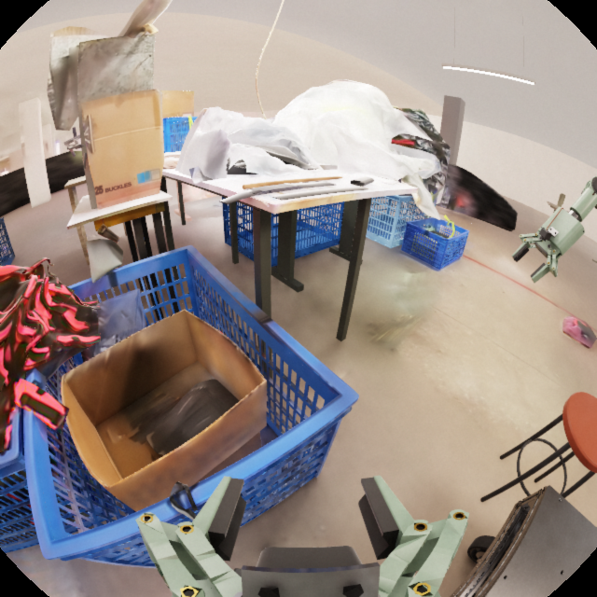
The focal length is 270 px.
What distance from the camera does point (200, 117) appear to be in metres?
0.733

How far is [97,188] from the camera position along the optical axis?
2.424 feet

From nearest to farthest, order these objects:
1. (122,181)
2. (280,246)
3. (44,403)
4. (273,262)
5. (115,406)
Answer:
1. (44,403)
2. (115,406)
3. (122,181)
4. (280,246)
5. (273,262)

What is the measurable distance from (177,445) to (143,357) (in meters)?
0.247

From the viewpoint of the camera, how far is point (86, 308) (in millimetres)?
628

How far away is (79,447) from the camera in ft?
1.073

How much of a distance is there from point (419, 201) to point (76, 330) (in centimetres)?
117.7

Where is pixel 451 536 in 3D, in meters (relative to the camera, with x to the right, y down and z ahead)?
(0.061, 0.095, 0.064)

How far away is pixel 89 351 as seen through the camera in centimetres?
70.9

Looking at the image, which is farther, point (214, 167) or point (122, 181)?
point (122, 181)

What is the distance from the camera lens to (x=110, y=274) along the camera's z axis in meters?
0.766

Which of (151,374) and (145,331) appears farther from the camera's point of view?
(151,374)

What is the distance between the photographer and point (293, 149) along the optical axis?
2.807 ft

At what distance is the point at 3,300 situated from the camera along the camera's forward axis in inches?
14.91

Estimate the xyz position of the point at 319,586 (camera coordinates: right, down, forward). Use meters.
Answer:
(0.004, 0.055, 0.030)

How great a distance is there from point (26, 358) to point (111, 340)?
1.313ft

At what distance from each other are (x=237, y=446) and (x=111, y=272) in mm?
703
